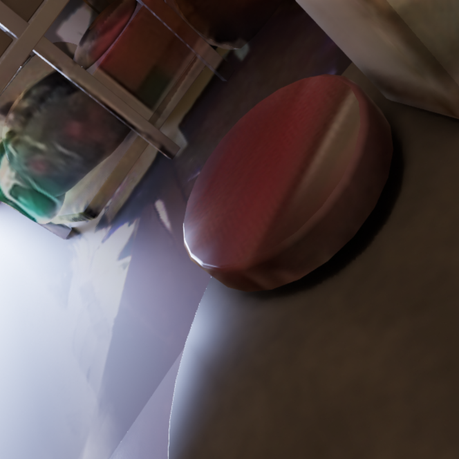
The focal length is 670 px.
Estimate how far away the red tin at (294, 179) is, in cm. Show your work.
True size ≈ 13.5 cm
Opposite edges: (204, 270), (373, 101)
Size in the image = sqrt((373 - 204)^2 + (270 - 101)^2) = 239 px
Distance from the camera = focal length * true size / size in the image = 670 * 13.5 / 239 = 37.8 cm
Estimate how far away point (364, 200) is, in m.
0.349
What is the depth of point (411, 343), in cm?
31.5
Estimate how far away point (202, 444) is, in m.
0.374
